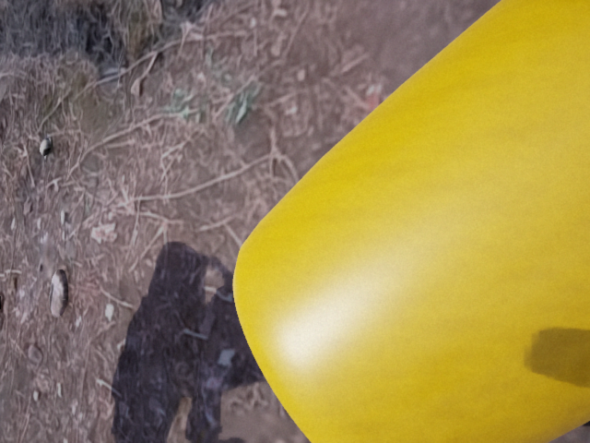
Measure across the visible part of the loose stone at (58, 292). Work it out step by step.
True size ~ 4.9 cm
Edges: (58, 269), (58, 316)
Size in the image = 316 - 269 = 47 px
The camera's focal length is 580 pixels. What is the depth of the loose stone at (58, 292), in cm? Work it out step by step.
Depth = focal length * true size / size in the image = 580 * 4.9 / 47 = 60.5 cm
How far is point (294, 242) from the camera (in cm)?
19.0
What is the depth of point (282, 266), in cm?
18.9
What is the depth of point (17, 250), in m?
0.690
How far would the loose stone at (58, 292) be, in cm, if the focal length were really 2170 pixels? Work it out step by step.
Depth = focal length * true size / size in the image = 2170 * 4.9 / 47 = 226.2 cm
